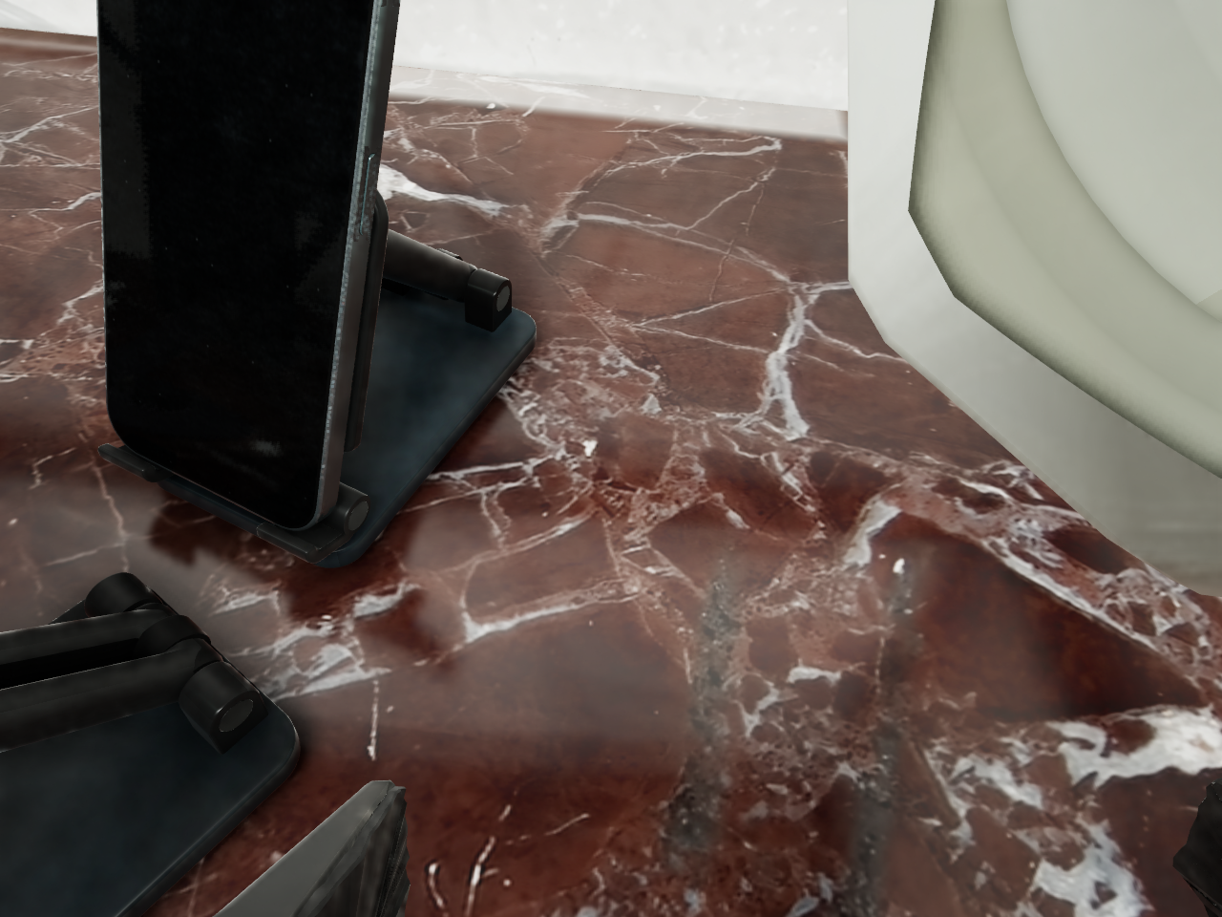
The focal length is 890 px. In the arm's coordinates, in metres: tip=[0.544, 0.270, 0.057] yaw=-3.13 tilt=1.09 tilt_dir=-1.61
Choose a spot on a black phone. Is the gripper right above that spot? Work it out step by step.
Black phone: pixel (288, 102)
Going straight down, the gripper lands: below the picture
Offset right in the picture ≈ -0.090 m
Offset up in the picture ≈ 0.139 m
Picture right, in the arm's axes = (cos(yaw), sin(yaw)) = (cos(-3.13), sin(-3.13)) = (-1.000, -0.012)
Picture up, in the arm's axes = (-sin(yaw), cos(yaw)) = (0.012, -1.000)
Move = offset right * picture right + offset up * picture up = -0.090 * (-1.000, -0.012) + 0.139 * (0.012, -1.000) = (0.092, -0.138) m
New position = tip + move = (0.544, 0.270) + (0.092, -0.138) = (0.636, 0.132) m
Length of the move = sqrt(0.092^2 + (-0.138)^2) = 0.166 m
Lined up (within 0.02 m)? 0.166 >= 0.02, so no
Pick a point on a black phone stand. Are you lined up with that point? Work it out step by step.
Black phone stand: pixel (448, 330)
Going straight down, the gripper lands: below the picture
Offset right in the picture ≈ -0.069 m
Offset up in the picture ≈ 0.193 m
Picture right, in the arm's axes = (cos(yaw), sin(yaw)) = (cos(-3.13), sin(-3.13)) = (-1.000, -0.012)
Picture up, in the arm's axes = (-sin(yaw), cos(yaw)) = (0.012, -1.000)
Move = offset right * picture right + offset up * picture up = -0.069 * (-1.000, -0.012) + 0.193 * (0.012, -1.000) = (0.071, -0.192) m
New position = tip + move = (0.544, 0.270) + (0.071, -0.192) = (0.615, 0.078) m
Length of the move = sqrt(0.071^2 + (-0.192)^2) = 0.205 m
Lined up (within 0.02 m)? 0.205 >= 0.02, so no
